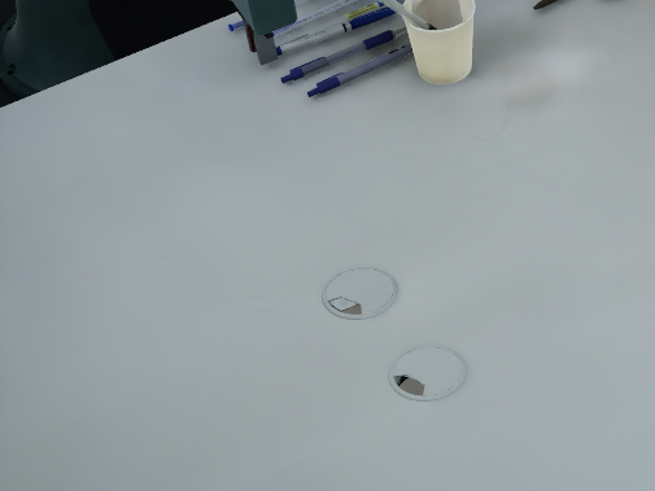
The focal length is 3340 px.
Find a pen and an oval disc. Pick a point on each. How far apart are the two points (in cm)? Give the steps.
Pen: at (398, 31), depth ≈ 320.5 cm
Oval disc: at (370, 297), depth ≈ 291.9 cm
Difference in the image plane ≈ 23.7 cm
Depth difference = 320.5 − 291.9 = 28.6 cm
Total distance = √(difference in the image plane² + depth difference²) = √(23.7² + 28.6²) = 37.1 cm
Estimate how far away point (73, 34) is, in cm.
391.7
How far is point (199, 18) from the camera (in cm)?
371.9
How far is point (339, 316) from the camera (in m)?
2.906
